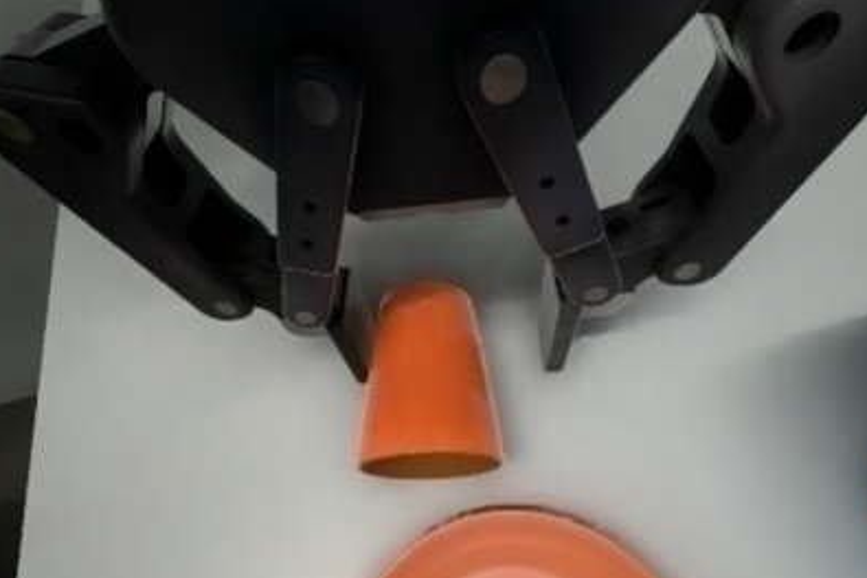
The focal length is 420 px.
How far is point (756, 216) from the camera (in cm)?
7.8
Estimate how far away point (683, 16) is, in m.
0.055
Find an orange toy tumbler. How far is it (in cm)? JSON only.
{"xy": [429, 431], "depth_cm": 10.0}
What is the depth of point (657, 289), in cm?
14.9
